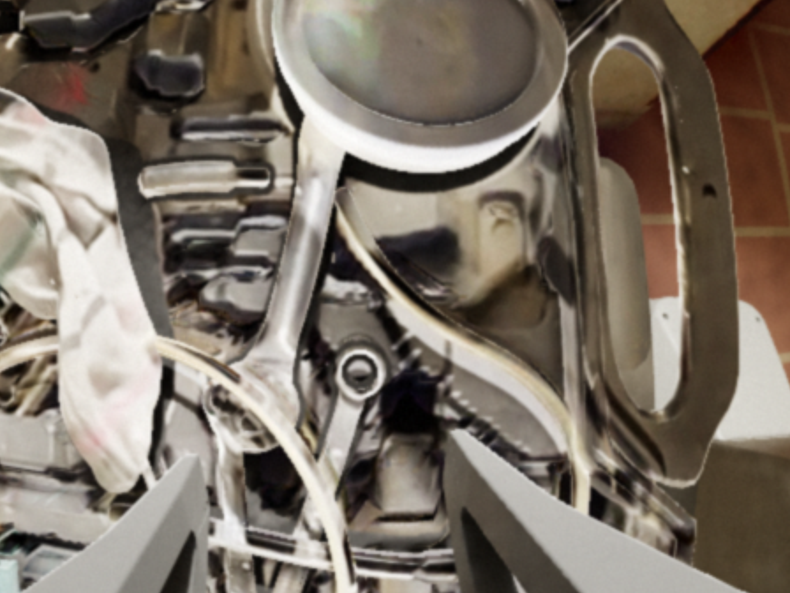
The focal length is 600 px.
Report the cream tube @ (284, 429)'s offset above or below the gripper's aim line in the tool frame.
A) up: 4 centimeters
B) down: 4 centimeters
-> B
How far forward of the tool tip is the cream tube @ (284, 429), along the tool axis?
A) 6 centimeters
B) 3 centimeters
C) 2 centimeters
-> A
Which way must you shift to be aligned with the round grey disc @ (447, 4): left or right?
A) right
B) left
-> A
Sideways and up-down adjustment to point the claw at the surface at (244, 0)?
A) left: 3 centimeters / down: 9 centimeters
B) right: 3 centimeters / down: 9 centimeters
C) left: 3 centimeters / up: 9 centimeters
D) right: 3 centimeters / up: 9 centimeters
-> C
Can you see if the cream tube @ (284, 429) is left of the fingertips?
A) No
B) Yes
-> B
